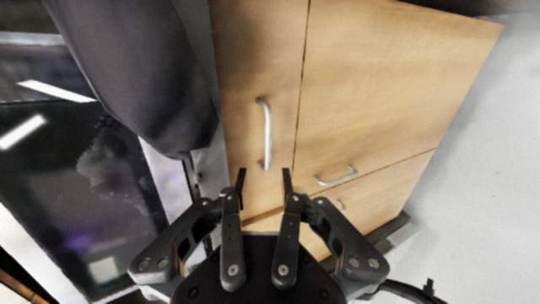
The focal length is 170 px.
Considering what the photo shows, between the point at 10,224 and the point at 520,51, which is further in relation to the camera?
the point at 520,51

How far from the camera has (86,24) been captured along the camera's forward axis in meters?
0.095

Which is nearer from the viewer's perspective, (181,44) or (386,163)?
(181,44)

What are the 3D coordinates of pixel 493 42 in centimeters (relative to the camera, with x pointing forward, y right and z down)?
(43.8, 56.5, -27.7)

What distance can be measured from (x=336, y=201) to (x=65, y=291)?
0.622 metres

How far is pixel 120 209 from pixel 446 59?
75.8 cm

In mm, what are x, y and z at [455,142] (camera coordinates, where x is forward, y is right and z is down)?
(631, 676, -35)

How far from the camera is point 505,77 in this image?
1.657 ft

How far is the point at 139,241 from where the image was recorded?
390 millimetres

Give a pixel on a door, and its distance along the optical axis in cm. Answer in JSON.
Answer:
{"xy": [369, 77], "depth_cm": 29.8}

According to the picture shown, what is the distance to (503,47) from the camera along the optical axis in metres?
0.499

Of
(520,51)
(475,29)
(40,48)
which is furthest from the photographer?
(520,51)

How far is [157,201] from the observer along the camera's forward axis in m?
0.373

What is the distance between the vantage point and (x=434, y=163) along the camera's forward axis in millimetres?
700

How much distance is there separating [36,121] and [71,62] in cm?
10.1

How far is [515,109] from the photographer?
19.77 inches

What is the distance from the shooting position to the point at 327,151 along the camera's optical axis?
1.109 feet

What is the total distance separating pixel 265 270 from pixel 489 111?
33.55 inches
